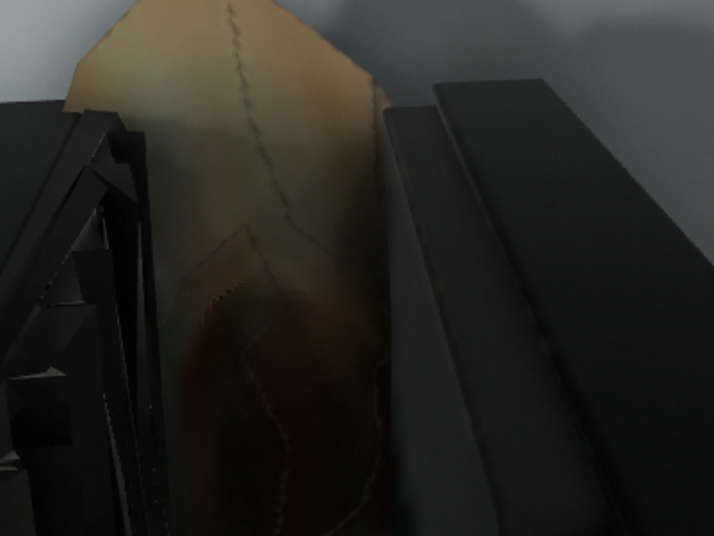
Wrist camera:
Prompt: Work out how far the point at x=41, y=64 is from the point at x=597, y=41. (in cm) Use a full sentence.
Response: The distance separating the point at x=41, y=64 and the point at x=597, y=41 is roughly 4.3 cm.

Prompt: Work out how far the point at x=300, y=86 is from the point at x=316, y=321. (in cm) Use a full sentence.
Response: The distance separating the point at x=300, y=86 and the point at x=316, y=321 is roughly 1.3 cm.

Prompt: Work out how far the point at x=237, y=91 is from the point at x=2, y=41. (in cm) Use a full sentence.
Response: The distance separating the point at x=237, y=91 and the point at x=2, y=41 is roughly 3.9 cm.

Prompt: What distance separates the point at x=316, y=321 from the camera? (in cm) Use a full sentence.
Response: The point at x=316, y=321 has a depth from the camera of 8.0 cm.

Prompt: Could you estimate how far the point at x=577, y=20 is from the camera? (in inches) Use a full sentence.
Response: The camera sees the point at x=577, y=20 at a depth of 4.3 in.

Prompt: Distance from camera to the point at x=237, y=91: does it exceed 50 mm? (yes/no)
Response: yes

